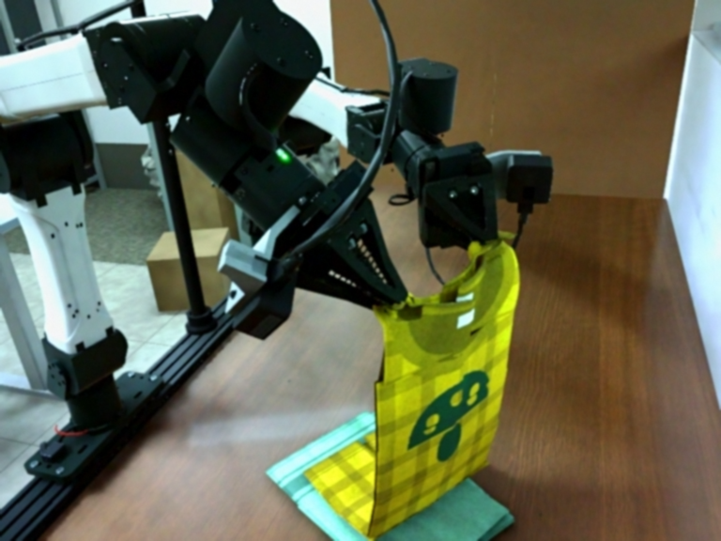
Is it the case that point (x=554, y=376) is closer to the camera than point (x=239, y=83)? Answer: no
Where along the depth axis is point (x=692, y=426), counting from the camera (millimeters)? Answer: ~784 millimetres
In terms of distance to the camera, which is greater: point (x=63, y=93) or point (x=516, y=357)? Answer: point (x=516, y=357)
Range to point (x=182, y=141) (millimeters)? Answer: ~431 millimetres
Estimate how far from the lens point (x=539, y=332) is. Give it in millimeters. Answer: ~997 millimetres
What's the length of the vector from point (x=554, y=376) to point (x=239, y=83) (millimeters)? Answer: ~680 millimetres
